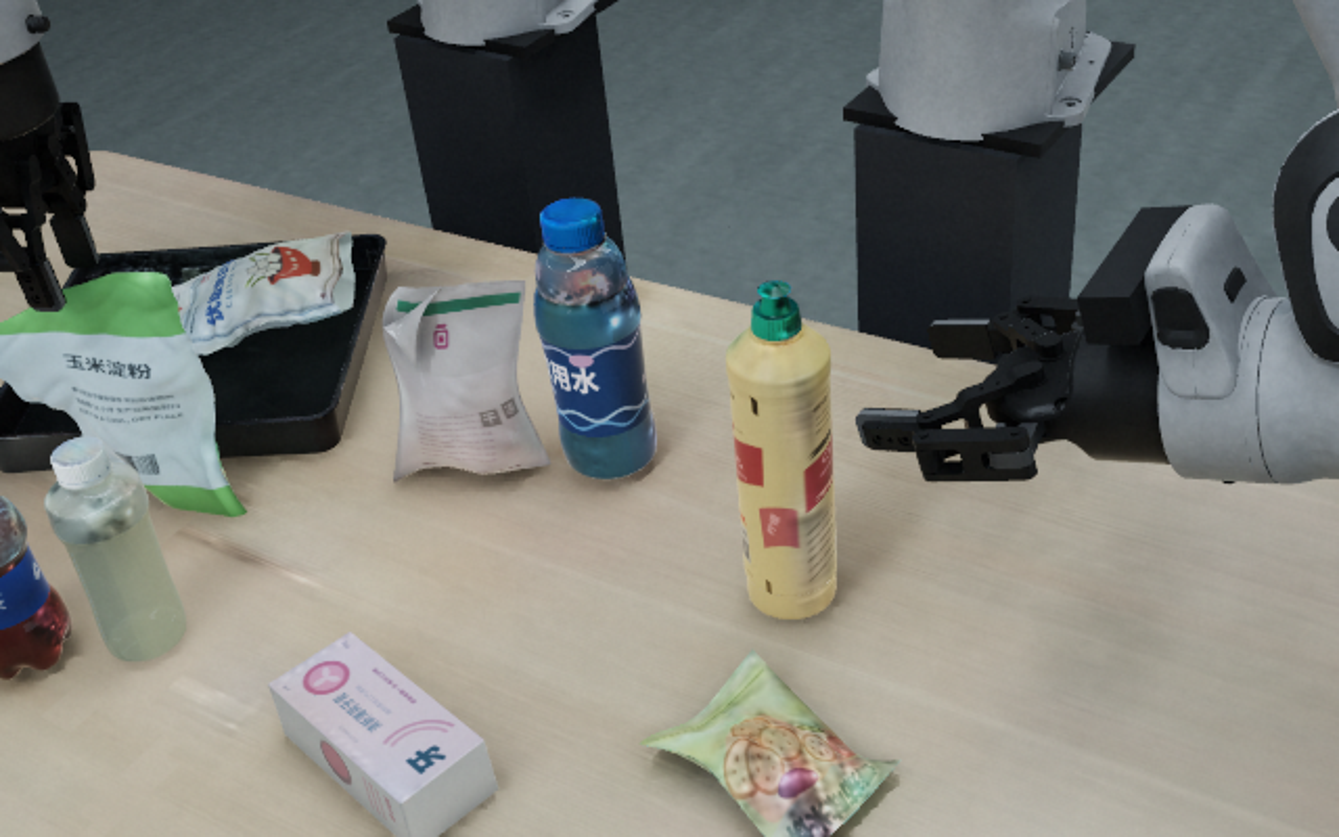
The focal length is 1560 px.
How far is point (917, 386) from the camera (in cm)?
118.2
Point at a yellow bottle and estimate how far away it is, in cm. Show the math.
Pixel: (783, 517)
Endpoints: (736, 473), (832, 469)
Span in the image = √((832 − 736)² + (473 − 469)²) = 96 px
True span ≈ 5.7 cm
Distance = focal length × true span ÷ span in the image = 1560 × 5.7 ÷ 96 = 92.6 cm
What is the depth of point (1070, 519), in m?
1.04
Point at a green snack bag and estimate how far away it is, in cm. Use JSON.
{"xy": [800, 766], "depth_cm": 86.1}
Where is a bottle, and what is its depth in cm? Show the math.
Pixel: (126, 582)
Endpoints: (79, 579), (160, 551)
Span in the image = √((160 − 79)² + (579 − 551)²) = 86 px
True span ≈ 5.1 cm
Distance = focal length × true span ÷ span in the image = 1560 × 5.1 ÷ 86 = 92.5 cm
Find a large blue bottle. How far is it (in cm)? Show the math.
Pixel: (609, 425)
Endpoints: (548, 367), (643, 351)
Span in the image = √((643 − 548)² + (367 − 351)²) = 96 px
True span ≈ 6.7 cm
Distance = focal length × true span ÷ span in the image = 1560 × 6.7 ÷ 96 = 108.9 cm
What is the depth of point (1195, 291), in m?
0.70
